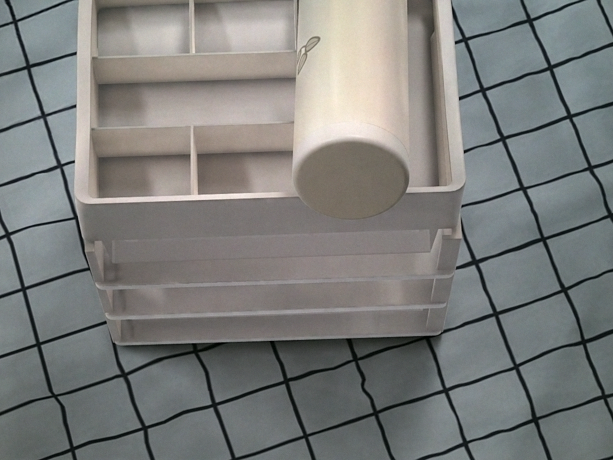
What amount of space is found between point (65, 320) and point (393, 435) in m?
0.227

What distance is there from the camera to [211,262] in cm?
126.3

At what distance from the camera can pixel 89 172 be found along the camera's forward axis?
1166mm

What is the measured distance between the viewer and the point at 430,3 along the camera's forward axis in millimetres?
1255

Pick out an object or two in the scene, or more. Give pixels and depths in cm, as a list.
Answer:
- cream-white cylinder (354, 46): 114.1 cm

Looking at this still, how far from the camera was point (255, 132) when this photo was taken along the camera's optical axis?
3.924ft

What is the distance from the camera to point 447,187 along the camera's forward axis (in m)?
1.154

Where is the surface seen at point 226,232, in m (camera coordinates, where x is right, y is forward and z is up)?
(-0.045, 1.202, -0.001)

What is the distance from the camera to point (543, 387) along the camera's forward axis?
136.6 centimetres

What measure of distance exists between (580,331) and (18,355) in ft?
1.199

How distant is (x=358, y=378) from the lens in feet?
4.503

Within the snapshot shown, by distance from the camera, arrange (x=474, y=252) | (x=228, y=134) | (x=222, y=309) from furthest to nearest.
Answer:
(x=474, y=252), (x=222, y=309), (x=228, y=134)

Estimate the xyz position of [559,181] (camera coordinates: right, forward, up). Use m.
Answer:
(0.169, 1.421, 0.032)

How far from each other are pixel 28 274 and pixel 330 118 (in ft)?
1.195

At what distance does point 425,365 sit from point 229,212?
253 mm

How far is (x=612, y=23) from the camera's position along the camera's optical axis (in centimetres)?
145.2

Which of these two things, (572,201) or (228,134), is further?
(572,201)

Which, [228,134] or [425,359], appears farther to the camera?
[425,359]
